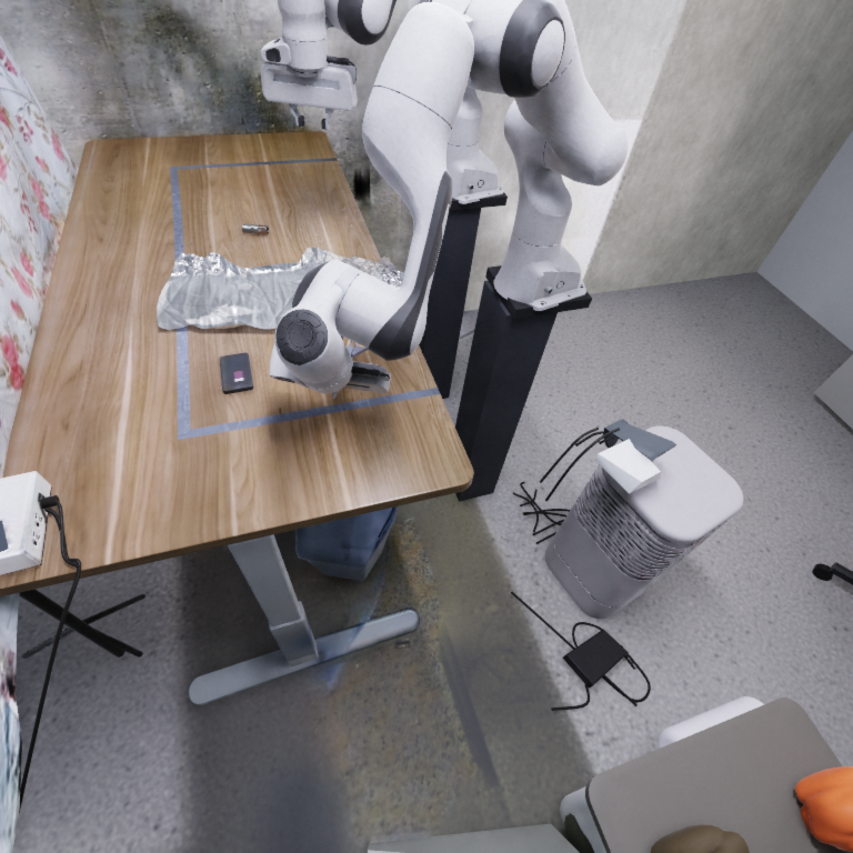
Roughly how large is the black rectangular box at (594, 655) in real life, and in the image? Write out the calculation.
Real size ~ 16.3 cm
Edges: (576, 672), (614, 638)
Size in the image = sqrt((614 - 576)**2 + (672 - 638)**2) = 51 px
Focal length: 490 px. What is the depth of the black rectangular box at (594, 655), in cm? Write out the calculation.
Depth = focal length * real size / size in the image = 490 * 16.3 / 51 = 156.6 cm
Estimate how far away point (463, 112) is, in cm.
127.2
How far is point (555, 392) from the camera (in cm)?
221.4
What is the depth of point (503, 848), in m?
1.055
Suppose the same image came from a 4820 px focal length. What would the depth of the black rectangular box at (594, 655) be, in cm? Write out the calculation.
Depth = focal length * real size / size in the image = 4820 * 16.3 / 51 = 1540.5 cm
